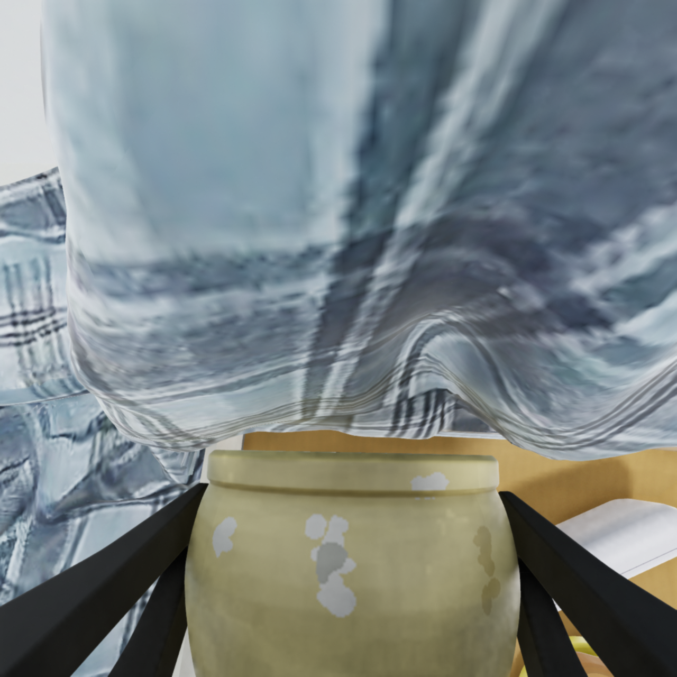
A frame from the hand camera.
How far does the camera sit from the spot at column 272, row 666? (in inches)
~2.4 in
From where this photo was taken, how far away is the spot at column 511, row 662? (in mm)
~73 mm
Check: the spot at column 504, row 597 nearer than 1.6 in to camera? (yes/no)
No
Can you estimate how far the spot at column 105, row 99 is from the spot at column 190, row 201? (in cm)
~0.7 cm
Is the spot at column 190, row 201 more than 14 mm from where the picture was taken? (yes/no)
Yes
